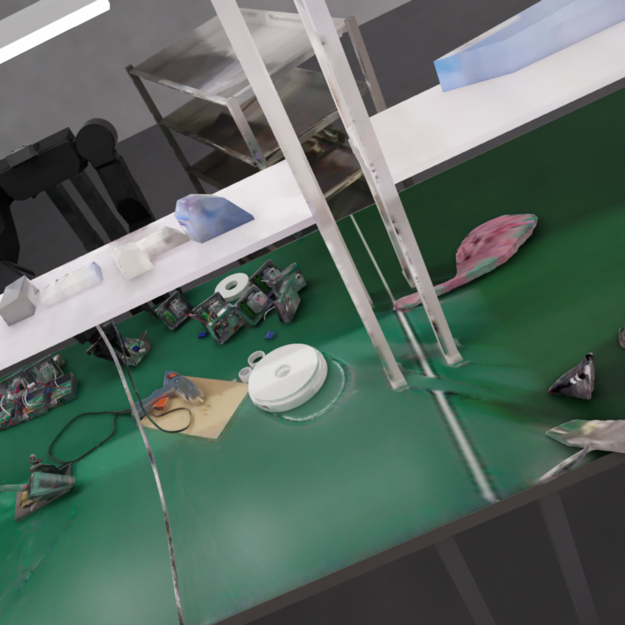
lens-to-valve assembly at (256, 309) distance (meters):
2.08
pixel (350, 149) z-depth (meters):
2.62
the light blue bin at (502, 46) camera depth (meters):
1.53
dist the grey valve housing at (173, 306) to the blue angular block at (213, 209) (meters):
0.76
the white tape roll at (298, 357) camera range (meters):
1.85
